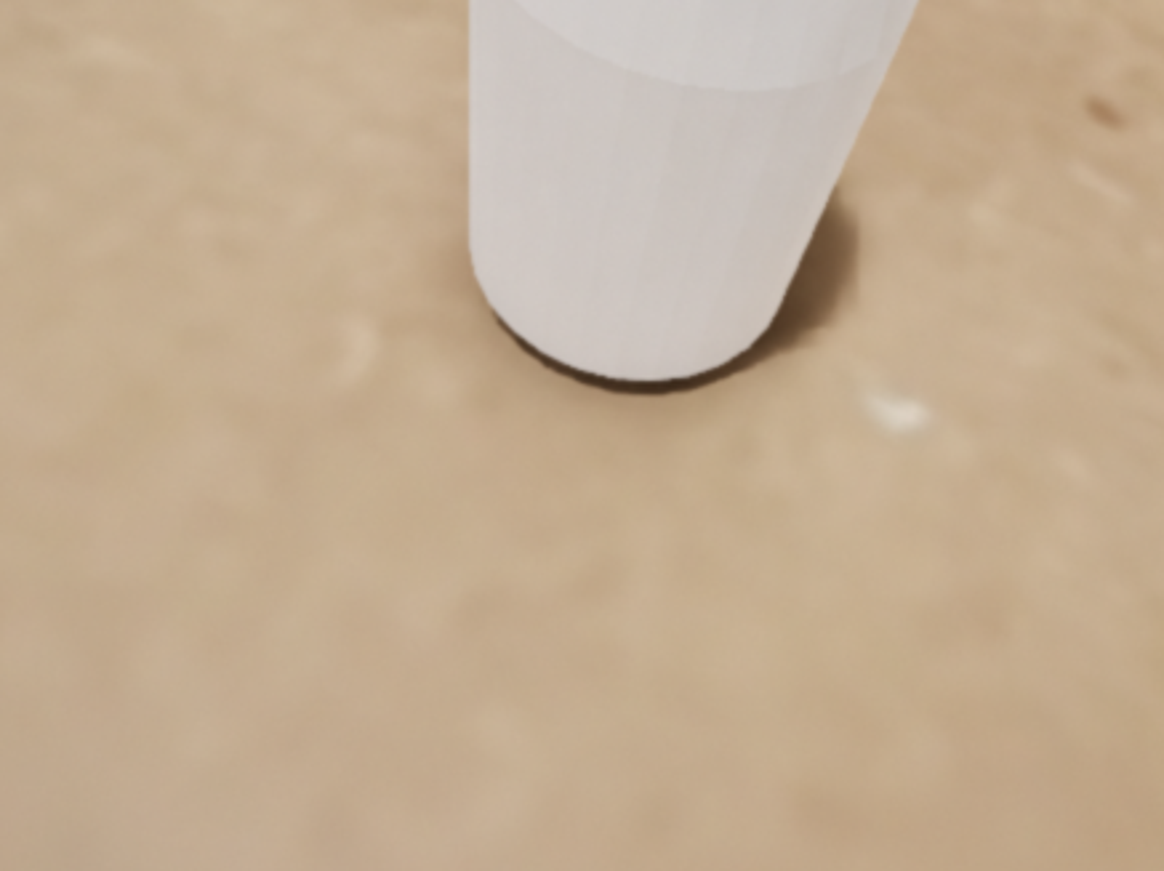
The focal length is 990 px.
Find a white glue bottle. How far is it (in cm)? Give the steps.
Pixel: (731, 91)
Edges: (468, 43), (899, 43)
Size in pixels = 899 - 468 = 431 px
Actual size ≈ 3.7 cm
Distance from the camera = focal length · actual size / size in pixels = 990 · 3.7 / 431 = 8.5 cm
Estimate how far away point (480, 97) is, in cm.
9.4
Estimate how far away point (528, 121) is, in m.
0.09
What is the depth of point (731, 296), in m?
0.10
